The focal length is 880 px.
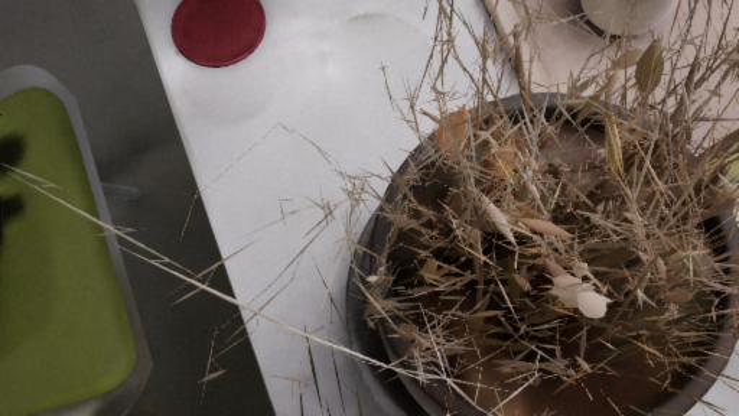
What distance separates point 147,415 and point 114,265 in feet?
0.935

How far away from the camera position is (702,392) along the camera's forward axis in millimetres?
504

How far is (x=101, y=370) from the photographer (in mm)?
996

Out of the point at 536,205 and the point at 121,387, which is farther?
the point at 121,387

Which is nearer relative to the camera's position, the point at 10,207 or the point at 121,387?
the point at 121,387

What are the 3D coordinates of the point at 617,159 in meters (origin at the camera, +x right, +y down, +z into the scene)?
(0.093, -0.018, 0.332)

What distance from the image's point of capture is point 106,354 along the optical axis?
1001 millimetres

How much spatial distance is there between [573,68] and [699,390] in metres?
0.373

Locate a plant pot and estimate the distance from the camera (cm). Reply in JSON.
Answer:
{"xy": [497, 249], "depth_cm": 54.9}

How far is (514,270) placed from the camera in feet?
1.530

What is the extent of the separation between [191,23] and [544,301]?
49.3cm

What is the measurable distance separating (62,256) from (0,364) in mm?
140

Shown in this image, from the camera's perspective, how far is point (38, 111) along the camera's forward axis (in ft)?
3.644

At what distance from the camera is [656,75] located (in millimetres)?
301

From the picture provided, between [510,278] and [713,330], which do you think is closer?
[510,278]

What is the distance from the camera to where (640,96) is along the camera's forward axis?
303 mm

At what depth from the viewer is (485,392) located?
0.525m

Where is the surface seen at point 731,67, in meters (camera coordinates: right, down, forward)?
(0.166, -0.065, 0.406)
